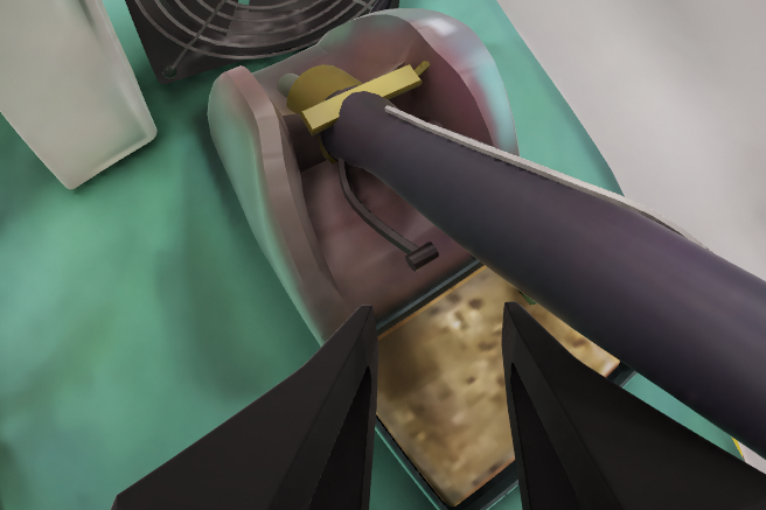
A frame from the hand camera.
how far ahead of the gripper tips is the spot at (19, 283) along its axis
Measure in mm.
Approx. 24 mm.
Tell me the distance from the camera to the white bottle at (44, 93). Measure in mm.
Approx. 115 mm.
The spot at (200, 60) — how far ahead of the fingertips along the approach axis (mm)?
Approx. 118 mm.
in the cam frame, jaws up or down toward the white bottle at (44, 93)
Up.
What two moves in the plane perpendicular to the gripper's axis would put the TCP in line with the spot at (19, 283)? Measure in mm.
Left by 176 mm and down by 15 mm.
